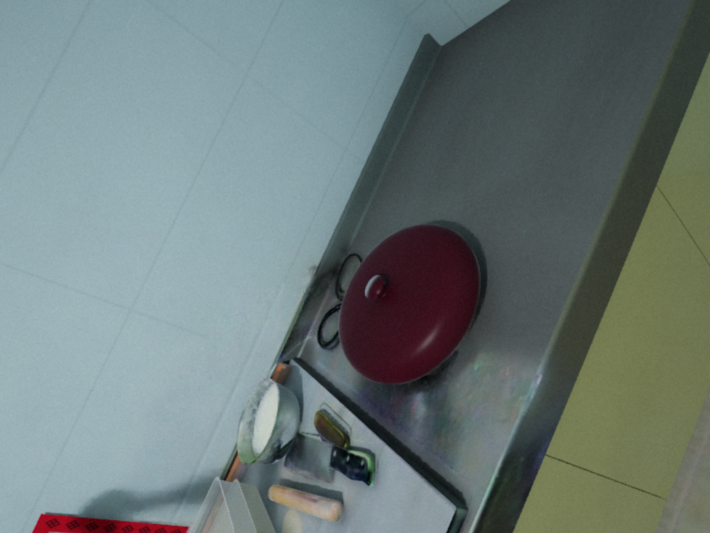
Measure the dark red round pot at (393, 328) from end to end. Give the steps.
True size ≈ 27.1 cm
Endpoints: (371, 380), (448, 227)
Apparent size = √((448 - 371)² + (380 - 227)²) = 171 px
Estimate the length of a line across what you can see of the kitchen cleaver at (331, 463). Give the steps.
True size ≈ 7.0 cm
Endpoints: (325, 481), (338, 446)
Apparent size = √((338 - 325)² + (481 - 446)²) = 37 px
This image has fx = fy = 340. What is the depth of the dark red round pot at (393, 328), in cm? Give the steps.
Depth = focal length · true size / apparent size = 340 · 27.1 / 171 = 53.9 cm
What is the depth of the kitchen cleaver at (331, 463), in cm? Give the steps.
Depth = focal length · true size / apparent size = 340 · 7.0 / 37 = 64.3 cm
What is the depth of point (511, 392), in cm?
43.8
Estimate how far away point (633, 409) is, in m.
0.596
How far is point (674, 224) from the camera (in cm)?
56.5
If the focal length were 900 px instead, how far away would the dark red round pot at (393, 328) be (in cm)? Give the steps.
Depth = focal length · true size / apparent size = 900 · 27.1 / 171 = 142.6 cm
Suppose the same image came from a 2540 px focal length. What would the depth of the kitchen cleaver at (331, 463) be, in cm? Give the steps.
Depth = focal length · true size / apparent size = 2540 · 7.0 / 37 = 480.5 cm
